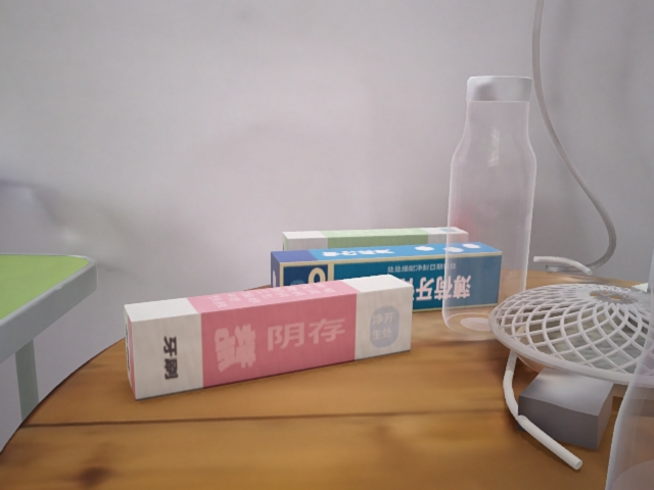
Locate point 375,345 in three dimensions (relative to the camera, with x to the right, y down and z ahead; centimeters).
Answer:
(3.6, 7.5, 44.0)

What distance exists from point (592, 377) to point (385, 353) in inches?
5.60

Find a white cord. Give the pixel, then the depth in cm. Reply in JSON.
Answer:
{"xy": [570, 458], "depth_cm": 30.8}

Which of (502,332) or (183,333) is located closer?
(183,333)

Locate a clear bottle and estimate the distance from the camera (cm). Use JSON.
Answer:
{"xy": [502, 107], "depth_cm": 45.5}

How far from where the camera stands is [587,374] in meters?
0.374

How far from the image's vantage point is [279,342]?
1.326ft

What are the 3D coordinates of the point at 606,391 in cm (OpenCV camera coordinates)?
(16.3, 8.6, 34.7)

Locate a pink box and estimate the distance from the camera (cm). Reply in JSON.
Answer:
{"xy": [343, 308], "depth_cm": 42.1}

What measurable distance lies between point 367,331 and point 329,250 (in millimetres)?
127

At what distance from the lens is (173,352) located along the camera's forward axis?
373 millimetres

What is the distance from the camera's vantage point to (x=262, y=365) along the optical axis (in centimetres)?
40.2

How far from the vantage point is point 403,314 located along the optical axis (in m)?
0.445

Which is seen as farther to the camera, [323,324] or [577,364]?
[323,324]

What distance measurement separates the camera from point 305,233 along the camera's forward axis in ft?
2.008

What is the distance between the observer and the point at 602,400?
336 millimetres

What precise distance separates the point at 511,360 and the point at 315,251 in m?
0.197

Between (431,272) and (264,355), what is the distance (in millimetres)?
200

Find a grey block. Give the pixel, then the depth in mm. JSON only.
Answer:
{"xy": [541, 402], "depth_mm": 334}

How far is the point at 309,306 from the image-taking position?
0.409m

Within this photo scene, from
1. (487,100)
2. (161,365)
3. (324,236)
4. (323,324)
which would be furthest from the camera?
(324,236)
